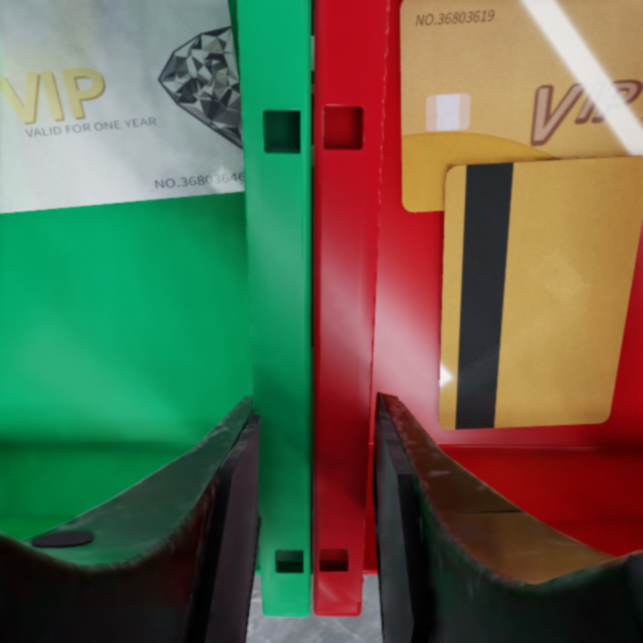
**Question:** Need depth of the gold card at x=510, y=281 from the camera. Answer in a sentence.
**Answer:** Looking through the camera, the gold card at x=510, y=281 is about 7.7 in away.

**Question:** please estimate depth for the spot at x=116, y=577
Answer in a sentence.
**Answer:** The z-distance from the camera to the spot at x=116, y=577 is 2.2 in.

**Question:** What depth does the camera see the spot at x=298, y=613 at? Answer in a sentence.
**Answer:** The distance from the camera to the spot at x=298, y=613 is 6.0 in.

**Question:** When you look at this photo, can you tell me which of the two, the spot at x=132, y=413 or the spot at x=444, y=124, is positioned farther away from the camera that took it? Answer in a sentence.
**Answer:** Between the spot at x=132, y=413 and the spot at x=444, y=124, the object deeper in the scene is the spot at x=132, y=413.

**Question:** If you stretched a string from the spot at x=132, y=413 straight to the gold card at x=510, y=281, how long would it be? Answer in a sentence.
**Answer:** The gold card at x=510, y=281 lies at a distance from the spot at x=132, y=413 of about 4.9 in.

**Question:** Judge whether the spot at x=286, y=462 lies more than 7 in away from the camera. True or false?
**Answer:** false

